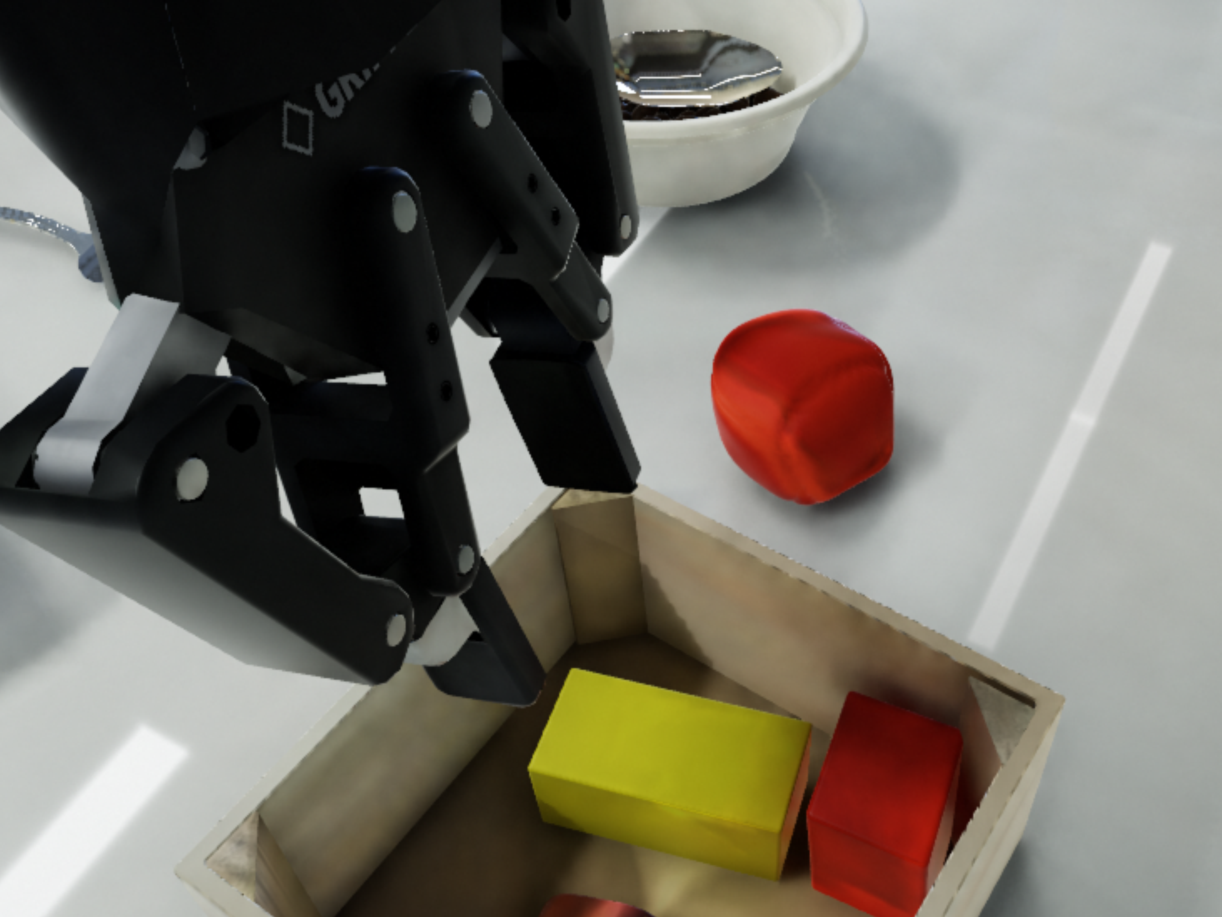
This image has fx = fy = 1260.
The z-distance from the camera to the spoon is 20.0 inches.
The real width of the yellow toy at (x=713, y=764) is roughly 1.6 inches.
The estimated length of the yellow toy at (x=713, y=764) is 2.5 inches.
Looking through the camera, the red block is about 10.7 inches away.
